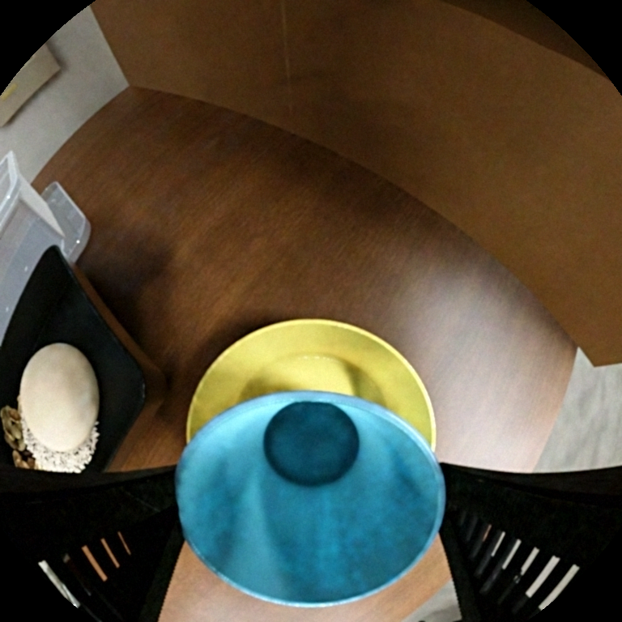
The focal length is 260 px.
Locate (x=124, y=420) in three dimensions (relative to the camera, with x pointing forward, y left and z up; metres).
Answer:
(0.148, 0.140, -0.082)

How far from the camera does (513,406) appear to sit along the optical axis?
0.497 feet

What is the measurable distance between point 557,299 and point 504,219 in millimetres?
90

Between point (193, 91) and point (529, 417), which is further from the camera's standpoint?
point (193, 91)

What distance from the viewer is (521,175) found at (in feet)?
0.350

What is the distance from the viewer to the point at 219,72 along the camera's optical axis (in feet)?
0.577

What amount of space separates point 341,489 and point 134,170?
335 millimetres

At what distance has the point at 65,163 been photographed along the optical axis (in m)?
0.230

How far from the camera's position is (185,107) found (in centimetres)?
23.6

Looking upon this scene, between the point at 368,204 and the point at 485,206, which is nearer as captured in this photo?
the point at 485,206

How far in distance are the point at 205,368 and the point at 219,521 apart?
0.109m

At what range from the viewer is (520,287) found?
6.87 inches

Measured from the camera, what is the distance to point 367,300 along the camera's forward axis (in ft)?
0.565

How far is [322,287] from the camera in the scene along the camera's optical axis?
0.572 feet

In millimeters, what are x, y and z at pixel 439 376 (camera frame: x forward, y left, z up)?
(159, -88, -44)

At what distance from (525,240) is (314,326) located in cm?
16.8

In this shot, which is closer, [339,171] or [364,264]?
[364,264]
